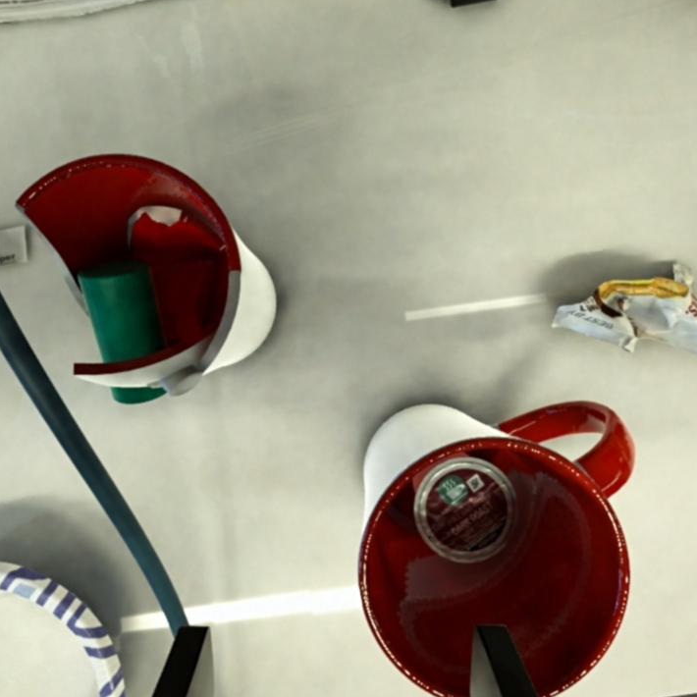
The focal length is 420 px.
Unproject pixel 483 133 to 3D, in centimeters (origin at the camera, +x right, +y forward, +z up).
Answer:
(8.2, 25.1, 13.3)

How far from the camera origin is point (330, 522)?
0.26 metres

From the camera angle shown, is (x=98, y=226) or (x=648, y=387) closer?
(x=98, y=226)

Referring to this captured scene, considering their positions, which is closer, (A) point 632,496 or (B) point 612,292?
(B) point 612,292

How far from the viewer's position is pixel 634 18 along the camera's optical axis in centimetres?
25.0

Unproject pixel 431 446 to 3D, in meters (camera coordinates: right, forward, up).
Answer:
(0.029, 0.154, -0.034)

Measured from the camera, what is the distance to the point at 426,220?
25.3 cm

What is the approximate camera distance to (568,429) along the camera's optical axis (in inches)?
8.53

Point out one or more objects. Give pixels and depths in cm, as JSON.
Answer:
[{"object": "green cylinder", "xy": [107, 303], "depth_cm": 17.2}, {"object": "small coffee pod", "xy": [455, 513], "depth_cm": 20.7}, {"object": "crumpled wrapper", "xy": [643, 313], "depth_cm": 23.0}, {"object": "dark blue cable", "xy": [1, 317], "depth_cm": 14.1}]

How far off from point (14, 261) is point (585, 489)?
0.32 metres

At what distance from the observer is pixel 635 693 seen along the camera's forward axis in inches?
10.31

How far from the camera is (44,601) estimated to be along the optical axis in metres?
0.22

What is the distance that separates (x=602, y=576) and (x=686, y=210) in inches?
8.78

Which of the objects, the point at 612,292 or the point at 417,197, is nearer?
the point at 612,292

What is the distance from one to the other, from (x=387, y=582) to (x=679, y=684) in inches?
8.65

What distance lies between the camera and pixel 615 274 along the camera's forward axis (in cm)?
25.4

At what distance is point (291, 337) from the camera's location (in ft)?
0.84

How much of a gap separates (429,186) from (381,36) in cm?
9.8
